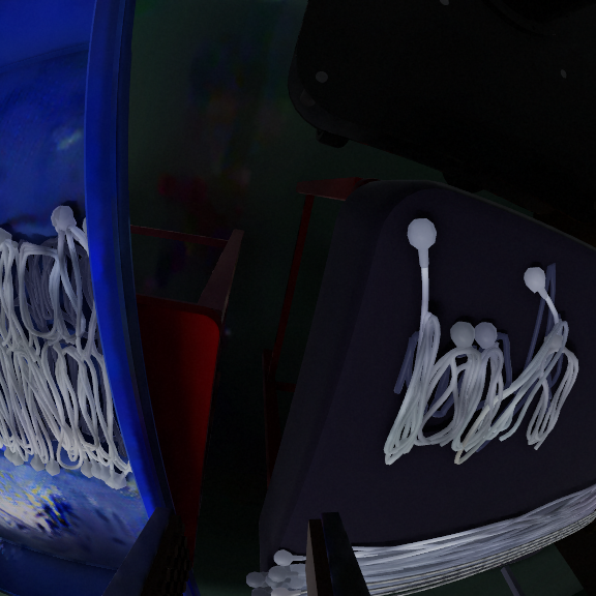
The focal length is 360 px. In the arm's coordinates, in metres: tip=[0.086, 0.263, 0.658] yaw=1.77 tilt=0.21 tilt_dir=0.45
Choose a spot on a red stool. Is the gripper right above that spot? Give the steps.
Red stool: pixel (184, 403)
Where the gripper would land: (254, 226)
Error right in the picture: about -0.056 m
Error up in the picture: about -0.079 m
Picture right, in the arm's axes = (cos(yaw), sin(yaw)) = (cos(1.77), sin(1.77)) = (-0.198, 0.980)
Picture up, in the arm's axes = (-sin(yaw), cos(yaw)) = (-0.980, -0.198)
Move = error right * picture right + error up * picture up = -0.056 * (-0.198, 0.980) + (-0.079) * (-0.980, -0.198) = (0.089, -0.039) m
Target = tip + move = (0.086, 0.263) + (0.089, -0.039) = (0.175, 0.224) m
Distance to move = sqrt(0.089^2 + (-0.039)^2) = 0.097 m
Lined up (within 0.02 m)? 0.097 >= 0.02, so no
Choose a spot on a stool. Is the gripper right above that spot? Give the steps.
Stool: pixel (332, 190)
Where the gripper would land: (254, 226)
Error right in the picture: about 0.084 m
Error up in the picture: about 0.079 m
Picture right, in the arm's axes = (cos(yaw), sin(yaw)) = (cos(1.77), sin(1.77)) = (-0.198, 0.980)
Picture up, in the arm's axes = (-sin(yaw), cos(yaw)) = (-0.980, -0.198)
Move = error right * picture right + error up * picture up = 0.084 * (-0.198, 0.980) + 0.079 * (-0.980, -0.198) = (-0.094, 0.067) m
Target = tip + move = (0.086, 0.263) + (-0.094, 0.067) = (-0.008, 0.330) m
Distance to move = sqrt((-0.094)^2 + 0.067^2) = 0.115 m
Lined up (within 0.02 m)? 0.115 >= 0.02, so no
